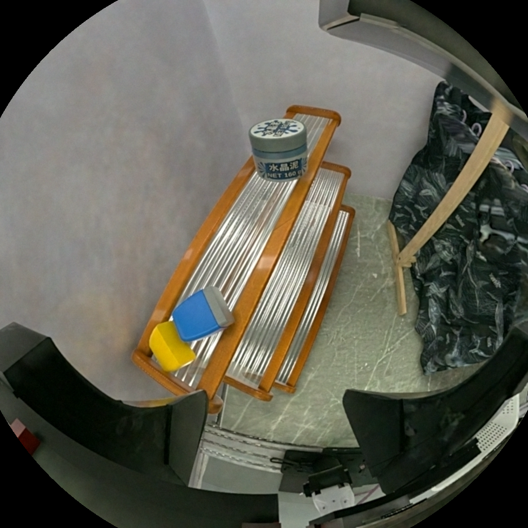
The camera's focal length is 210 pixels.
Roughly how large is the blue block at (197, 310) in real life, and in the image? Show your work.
True size ≈ 4.2 cm
Edge pixels: (190, 295), (211, 336)
Apparent size = √((211 − 190)² + (336 − 295)²) = 46 px
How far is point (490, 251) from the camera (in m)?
0.17
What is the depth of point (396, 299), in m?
0.44
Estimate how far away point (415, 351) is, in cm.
38.2
